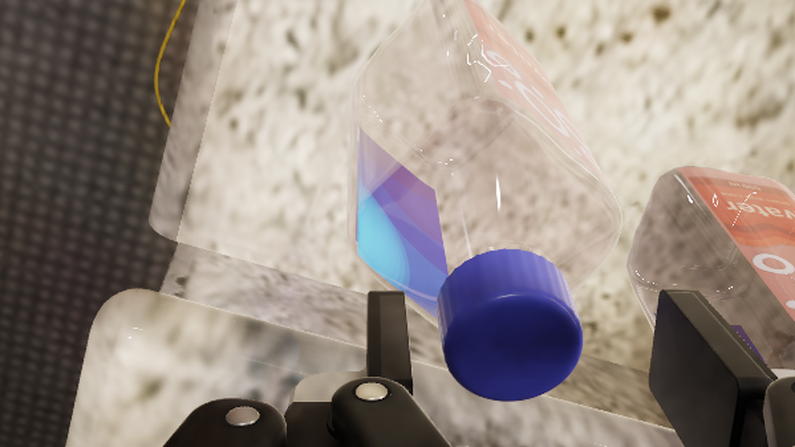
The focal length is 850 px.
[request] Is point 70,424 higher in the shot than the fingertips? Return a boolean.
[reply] False.
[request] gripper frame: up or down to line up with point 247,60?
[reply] Move up.
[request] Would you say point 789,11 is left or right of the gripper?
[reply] Right for point 789,11.
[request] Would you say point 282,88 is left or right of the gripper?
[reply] Left for point 282,88.
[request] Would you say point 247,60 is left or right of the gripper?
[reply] Left for point 247,60.
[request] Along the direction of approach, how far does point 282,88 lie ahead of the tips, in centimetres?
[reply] Approximately 18 cm.
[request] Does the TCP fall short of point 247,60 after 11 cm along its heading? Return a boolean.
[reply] True
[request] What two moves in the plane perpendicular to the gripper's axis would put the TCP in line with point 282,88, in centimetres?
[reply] It's 7 cm left and 2 cm up.
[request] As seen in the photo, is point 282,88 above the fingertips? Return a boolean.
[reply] True.
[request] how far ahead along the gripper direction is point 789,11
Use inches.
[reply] Around 7 in to go.
